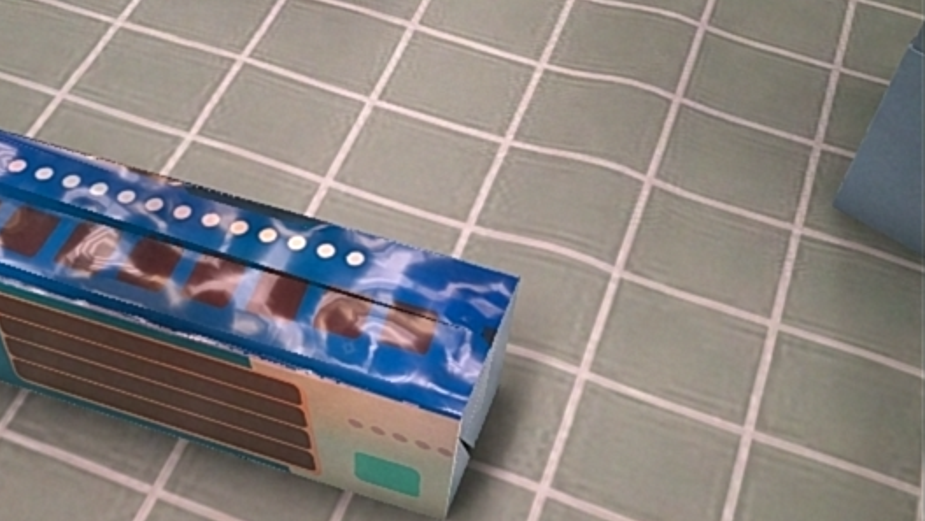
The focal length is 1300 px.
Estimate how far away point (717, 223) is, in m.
0.41
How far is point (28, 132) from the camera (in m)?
0.42
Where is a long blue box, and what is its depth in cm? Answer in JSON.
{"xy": [176, 272], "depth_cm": 32.3}
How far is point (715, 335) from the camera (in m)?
0.38
